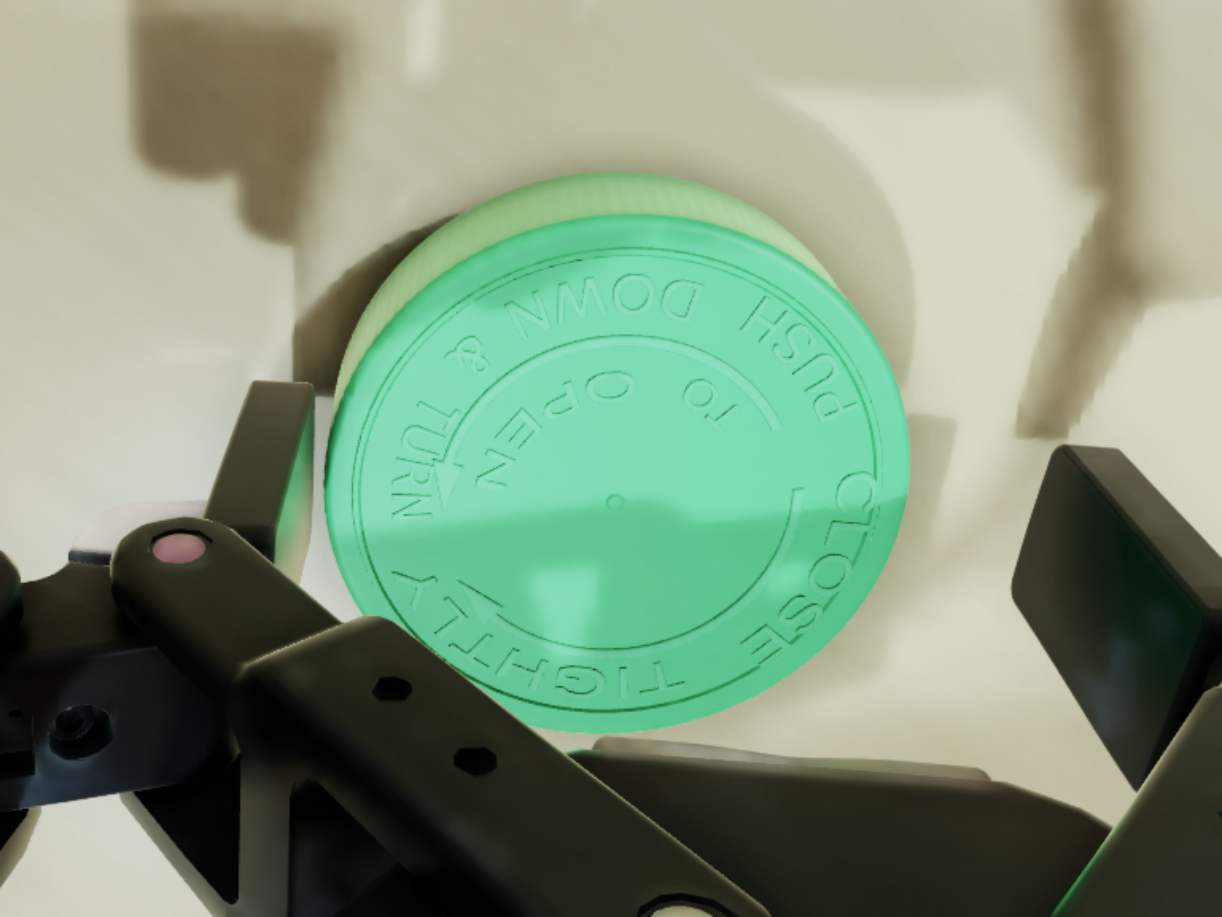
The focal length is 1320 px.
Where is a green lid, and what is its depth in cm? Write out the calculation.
Location: (511, 470)
Endpoints: (377, 290), (857, 610)
Size in pixels = √((857 - 377)² + (610 - 290)²) = 577 px
Physical size ≈ 7.1 cm
Depth = focal length · physical size / size in pixels = 1320 · 7.1 / 577 = 16.2 cm
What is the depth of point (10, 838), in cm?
11.2
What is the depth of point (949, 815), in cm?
9.3
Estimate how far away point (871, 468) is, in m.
0.155
